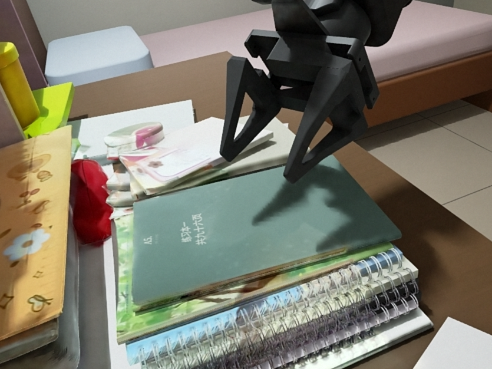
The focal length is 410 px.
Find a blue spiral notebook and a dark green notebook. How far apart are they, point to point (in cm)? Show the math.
Blue spiral notebook: pixel (143, 352), depth ≈ 27.2 cm
Dark green notebook: pixel (192, 236), depth ≈ 34.8 cm
Gap across the image ≈ 7.1 cm
Depth gap = 34.8 - 27.2 = 7.6 cm
Distance = √(gap across the image² + depth gap²) = √(7.1² + 7.6²) = 10.4 cm
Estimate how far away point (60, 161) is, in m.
0.449
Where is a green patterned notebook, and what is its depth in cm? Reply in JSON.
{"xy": [152, 322], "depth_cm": 28.6}
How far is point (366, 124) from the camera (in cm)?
31.9
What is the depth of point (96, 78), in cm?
157.1
